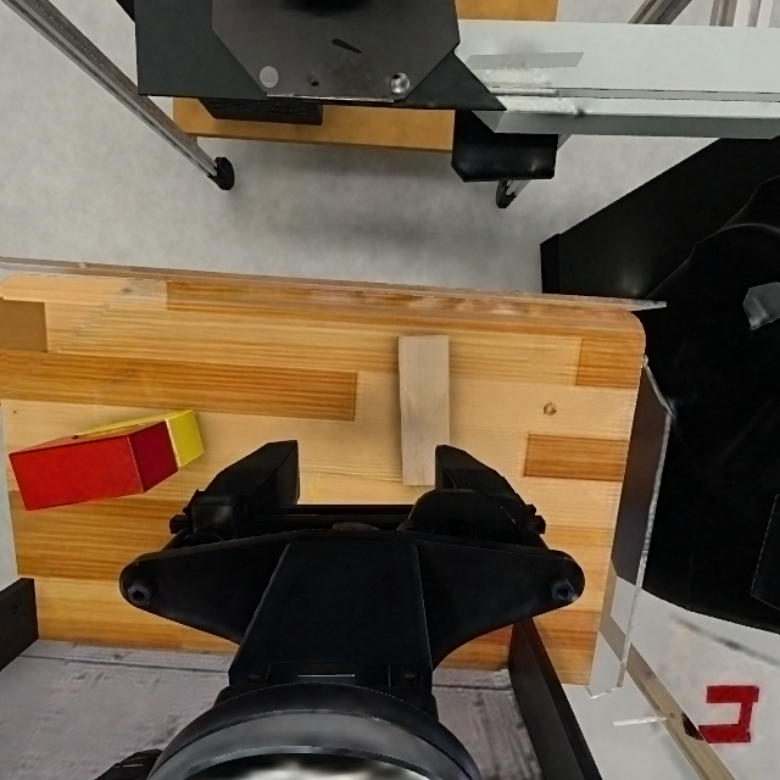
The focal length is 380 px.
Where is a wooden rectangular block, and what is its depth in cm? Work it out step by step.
Pixel: (421, 377)
Endpoints: (422, 335), (427, 484)
Apparent size = √((427 − 422)² + (484 − 335)²) = 149 px
Actual size ≈ 8.9 cm
Distance = focal length × actual size ÷ apparent size = 380 × 8.9 ÷ 149 = 22.7 cm
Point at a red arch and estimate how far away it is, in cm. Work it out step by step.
Pixel: (96, 463)
Endpoints: (89, 437), (99, 499)
Apparent size = √((99 − 89)² + (499 − 437)²) = 63 px
Actual size ≈ 3.1 cm
Distance = focal length × actual size ÷ apparent size = 380 × 3.1 ÷ 63 = 18.7 cm
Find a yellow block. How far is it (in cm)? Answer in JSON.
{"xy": [188, 436], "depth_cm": 22.4}
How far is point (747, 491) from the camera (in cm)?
29.4
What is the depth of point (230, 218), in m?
0.73
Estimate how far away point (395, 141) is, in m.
0.55
